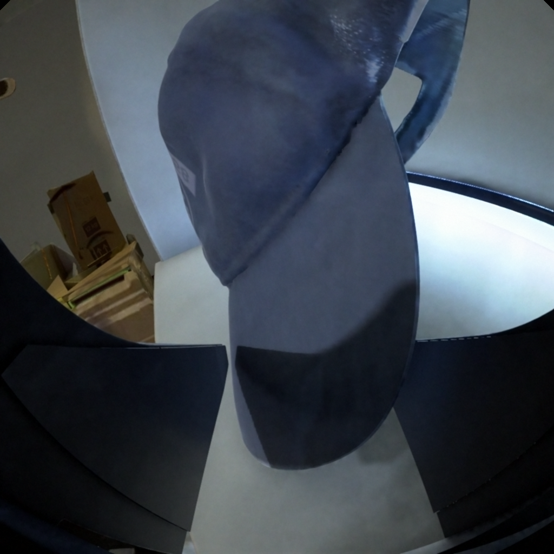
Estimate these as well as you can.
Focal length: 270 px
Measured in 3D, the distance from the spot at pixel (419, 414) to the tall carton at (76, 211) is 85.1 cm.
The camera's distance to the spot at pixel (213, 230) is greater than its distance to the spot at pixel (257, 143) by 2.7 cm.
The distance from the camera to the tall carton at (76, 211) is 59.6 cm.
The spot at pixel (228, 105) lies at roughly 8.2 cm from the camera.
The z-distance from the camera to the spot at pixel (419, 414) is 6.7 cm.
The distance from the camera to the spot at pixel (211, 427) is 7.6 cm.
From the lens, the spot at pixel (320, 444) is about 7.2 cm away.
